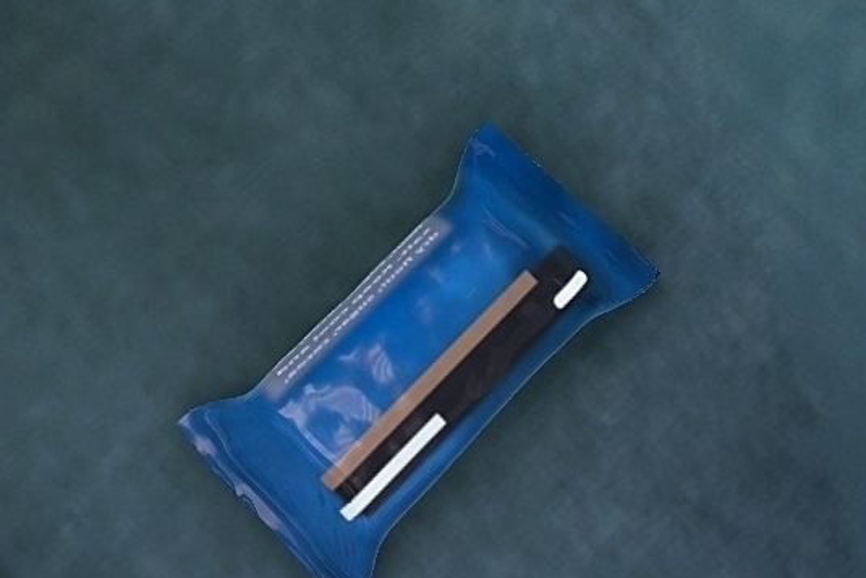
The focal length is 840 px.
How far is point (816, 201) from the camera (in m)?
0.26
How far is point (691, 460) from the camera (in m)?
0.24
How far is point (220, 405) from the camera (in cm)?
21.4
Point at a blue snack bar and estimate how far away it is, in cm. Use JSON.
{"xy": [340, 436], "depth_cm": 19.8}
